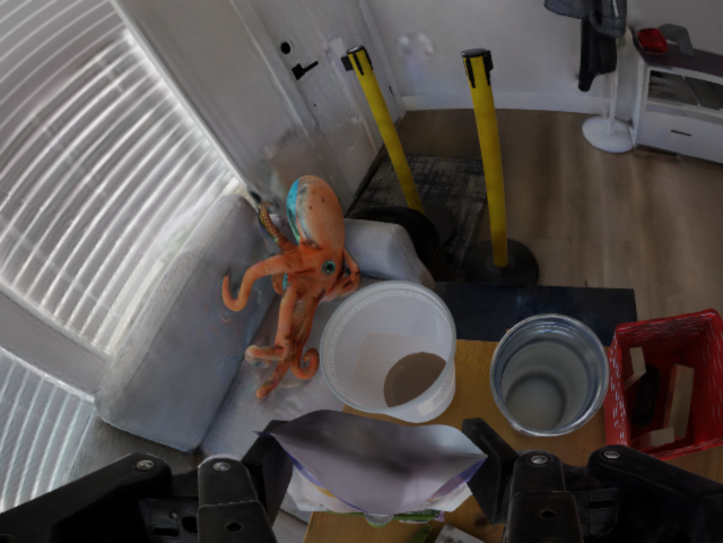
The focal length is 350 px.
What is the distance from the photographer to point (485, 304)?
0.981 meters

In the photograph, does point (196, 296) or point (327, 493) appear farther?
point (196, 296)

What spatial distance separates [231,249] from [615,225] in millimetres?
1692

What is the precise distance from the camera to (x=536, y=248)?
146.7cm

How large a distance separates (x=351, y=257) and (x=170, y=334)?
63.9 cm

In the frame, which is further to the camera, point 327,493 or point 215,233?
point 215,233

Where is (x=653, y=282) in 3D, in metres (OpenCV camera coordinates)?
(1.279, 0.047, 1.138)

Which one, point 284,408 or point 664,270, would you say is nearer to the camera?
point 284,408

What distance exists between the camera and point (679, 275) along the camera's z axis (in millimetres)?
1092

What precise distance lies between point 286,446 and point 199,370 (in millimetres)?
1081

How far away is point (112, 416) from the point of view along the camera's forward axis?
0.777 m

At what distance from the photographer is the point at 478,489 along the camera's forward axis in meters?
0.087

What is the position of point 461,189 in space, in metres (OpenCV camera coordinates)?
(0.556, -0.455, 1.834)

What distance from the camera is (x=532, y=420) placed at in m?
0.312

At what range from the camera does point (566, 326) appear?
253mm

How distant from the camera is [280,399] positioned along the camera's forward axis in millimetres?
1052

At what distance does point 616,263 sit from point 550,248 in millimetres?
327
